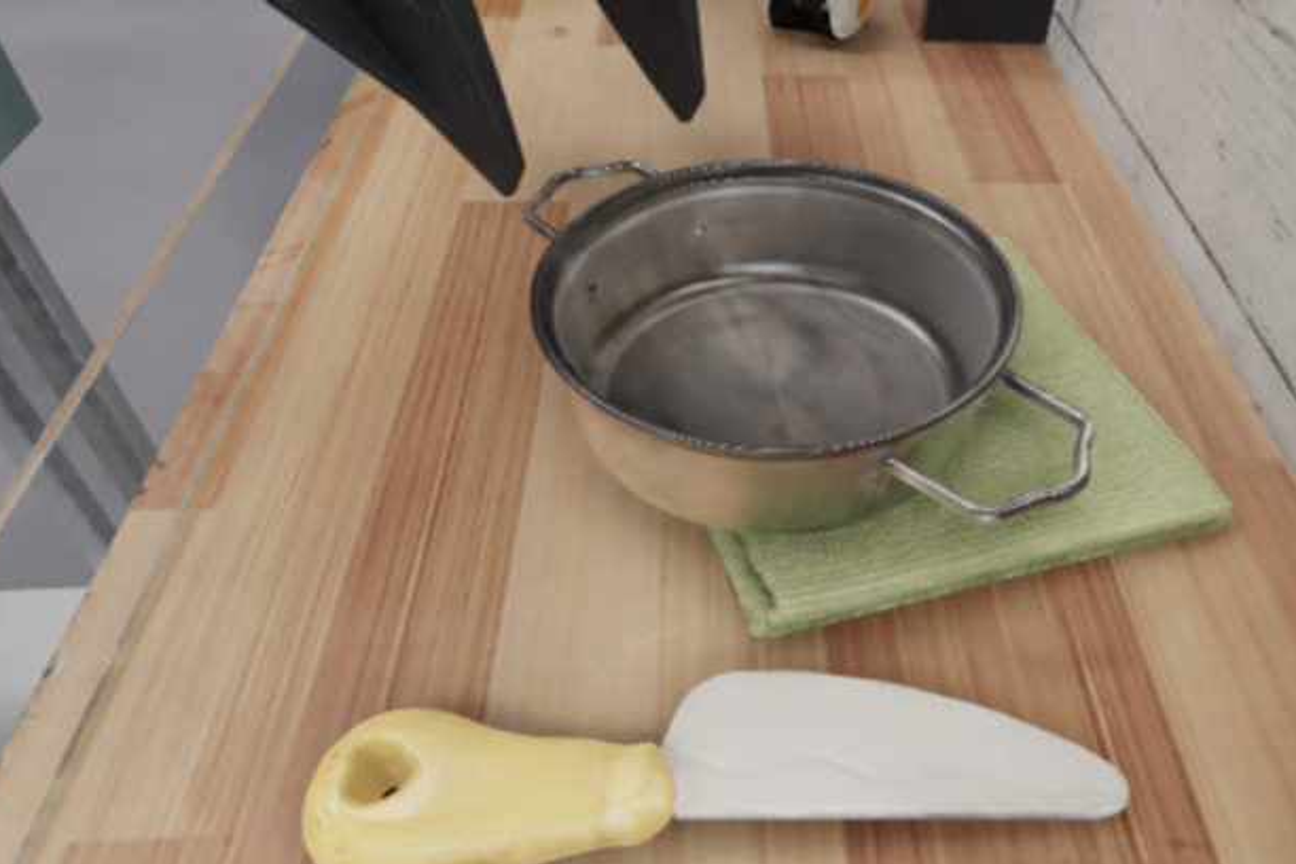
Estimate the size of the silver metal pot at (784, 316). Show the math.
Actual size ≈ 9.1 cm
Edge pixels: (542, 351), (1018, 342)
Apparent size = √((1018 − 542)² + (351 − 342)²) = 476 px
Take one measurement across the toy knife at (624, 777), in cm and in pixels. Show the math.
Actual size ≈ 11.6 cm
Edge pixels: (302, 814), (1046, 730)
Apparent size = √((1046 − 302)² + (814 − 730)²) = 749 px
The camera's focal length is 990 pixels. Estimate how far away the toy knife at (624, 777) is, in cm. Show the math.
Depth = focal length × actual size ÷ apparent size = 990 × 11.6 ÷ 749 = 15.3 cm
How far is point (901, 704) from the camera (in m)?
0.169
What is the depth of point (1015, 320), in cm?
19.5
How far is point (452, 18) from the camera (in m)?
0.190
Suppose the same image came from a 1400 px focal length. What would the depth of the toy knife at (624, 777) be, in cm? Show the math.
Depth = focal length × actual size ÷ apparent size = 1400 × 11.6 ÷ 749 = 21.7 cm
